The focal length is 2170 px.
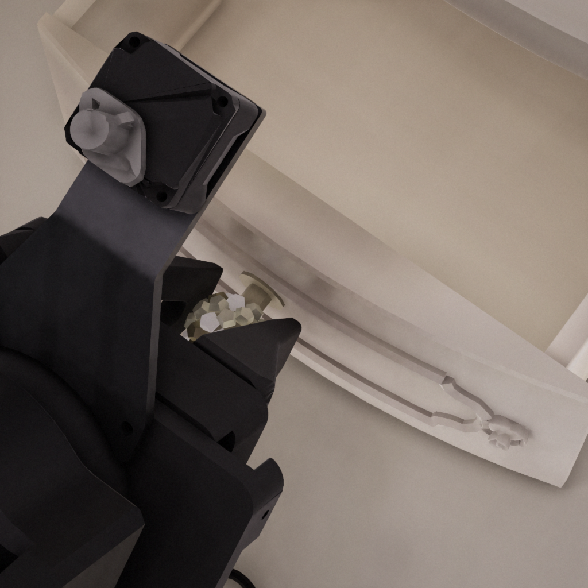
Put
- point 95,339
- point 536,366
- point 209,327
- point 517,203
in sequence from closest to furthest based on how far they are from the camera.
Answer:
point 95,339, point 536,366, point 209,327, point 517,203

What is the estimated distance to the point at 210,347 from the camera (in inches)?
18.26

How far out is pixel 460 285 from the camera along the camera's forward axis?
58.4 cm

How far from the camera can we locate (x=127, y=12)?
1.838ft

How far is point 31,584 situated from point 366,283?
0.137 meters

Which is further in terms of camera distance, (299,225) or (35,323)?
(299,225)

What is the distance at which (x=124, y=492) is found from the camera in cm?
44.7

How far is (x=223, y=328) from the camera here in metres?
0.530

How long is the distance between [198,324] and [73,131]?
0.474 feet

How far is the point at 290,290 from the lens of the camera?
522 mm

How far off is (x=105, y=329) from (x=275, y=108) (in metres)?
0.186

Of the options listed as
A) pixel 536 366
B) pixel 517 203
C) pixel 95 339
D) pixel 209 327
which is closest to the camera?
pixel 95 339

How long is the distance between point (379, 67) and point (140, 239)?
20.3cm

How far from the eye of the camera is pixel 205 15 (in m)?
0.616

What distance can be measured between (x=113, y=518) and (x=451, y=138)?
0.221 metres

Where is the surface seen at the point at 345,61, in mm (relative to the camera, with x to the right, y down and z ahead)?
(15, -66, 613)

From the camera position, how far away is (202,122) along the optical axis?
1.314 ft

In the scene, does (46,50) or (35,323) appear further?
(46,50)

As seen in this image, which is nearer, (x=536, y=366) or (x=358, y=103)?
(x=536, y=366)

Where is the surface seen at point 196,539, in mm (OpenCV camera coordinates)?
(-20, 50, 443)

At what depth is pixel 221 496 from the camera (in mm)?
437

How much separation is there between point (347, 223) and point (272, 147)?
0.099 m

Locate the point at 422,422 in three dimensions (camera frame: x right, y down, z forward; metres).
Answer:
(0.033, 0.033, 0.563)
